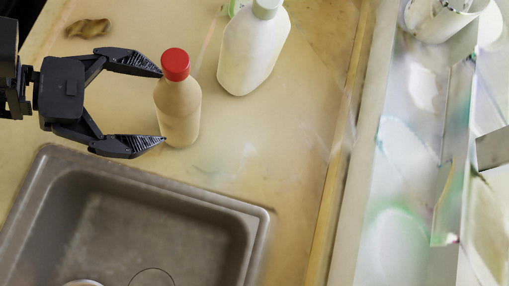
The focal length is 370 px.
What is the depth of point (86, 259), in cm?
70.8
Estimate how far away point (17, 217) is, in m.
0.553
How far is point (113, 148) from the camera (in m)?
0.466
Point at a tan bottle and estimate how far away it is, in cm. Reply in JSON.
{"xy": [179, 103], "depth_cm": 46.5}
